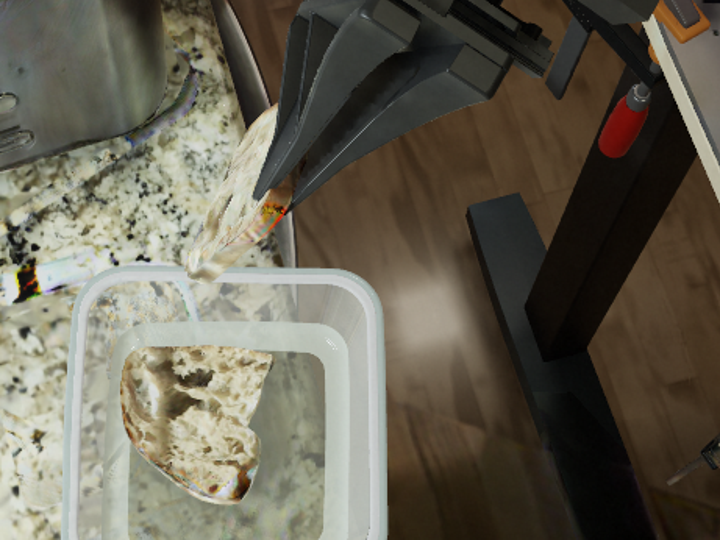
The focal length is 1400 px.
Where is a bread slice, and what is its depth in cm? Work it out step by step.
Location: (219, 462)
Edges: (179, 488), (202, 345)
Apparent size = √((202 − 179)² + (488 − 345)²) = 145 px
Physical size ≈ 8.0 cm
Depth = focal length × physical size / apparent size = 1400 × 8.0 / 145 = 77.2 cm
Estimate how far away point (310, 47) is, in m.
0.550
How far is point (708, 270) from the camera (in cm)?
185.1
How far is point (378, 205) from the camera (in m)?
1.844
